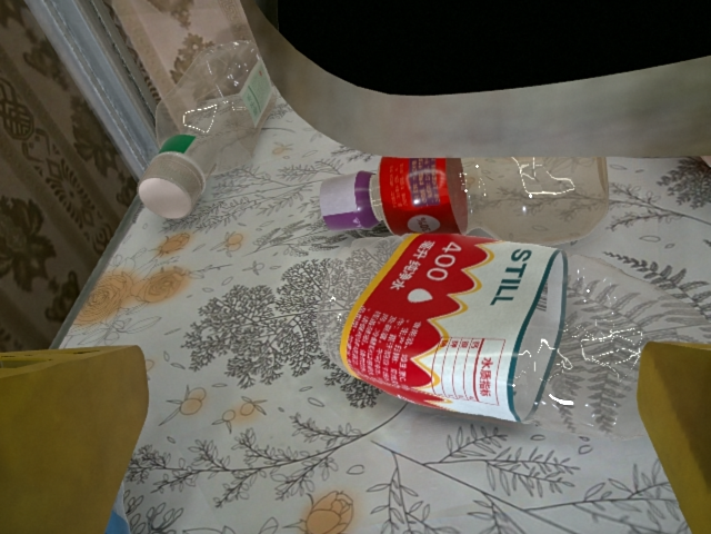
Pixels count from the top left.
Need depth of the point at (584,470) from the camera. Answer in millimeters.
204 millimeters
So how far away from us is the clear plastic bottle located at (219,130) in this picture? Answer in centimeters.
38.5 centimeters
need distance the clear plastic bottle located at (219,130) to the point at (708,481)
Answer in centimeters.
35.5 centimeters
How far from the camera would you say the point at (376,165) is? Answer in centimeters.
37.8 centimeters
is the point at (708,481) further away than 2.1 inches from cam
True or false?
true
